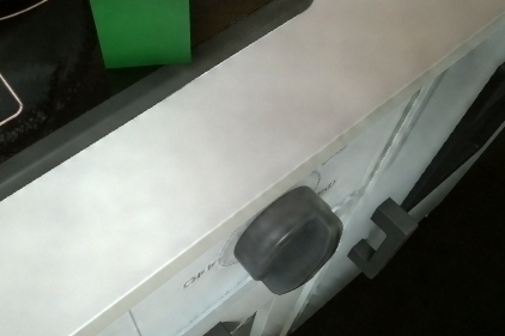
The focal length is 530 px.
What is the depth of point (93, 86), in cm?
15.9
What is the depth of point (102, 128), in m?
0.152
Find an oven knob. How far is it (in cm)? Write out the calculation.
Pixel: (308, 234)
Opposite edges: (253, 278), (327, 204)
Size in the image = √((327 - 253)² + (278 - 204)²) = 105 px
Real size ≈ 3.9 cm
Distance from the camera = focal length · real size / size in the image = 530 · 3.9 / 105 = 19.7 cm
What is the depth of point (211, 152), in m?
0.149
